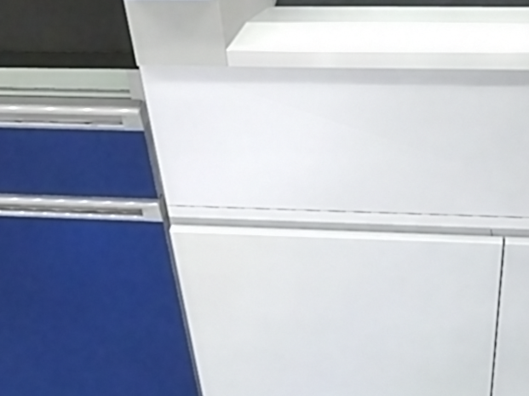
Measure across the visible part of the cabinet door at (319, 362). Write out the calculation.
Real span ≈ 37.2 cm
Opposite edges: (196, 358), (492, 369)
Span in the image = √((492 - 196)² + (369 - 358)²) = 296 px
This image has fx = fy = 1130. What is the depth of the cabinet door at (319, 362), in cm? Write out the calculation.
Distance = focal length · real span / span in the image = 1130 · 37.2 / 296 = 142.0 cm
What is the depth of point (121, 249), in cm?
151.6
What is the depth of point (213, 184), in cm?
124.1
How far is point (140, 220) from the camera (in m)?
1.47
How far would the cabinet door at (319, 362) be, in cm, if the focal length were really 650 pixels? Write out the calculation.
Distance = focal length · real span / span in the image = 650 · 37.2 / 296 = 81.7 cm
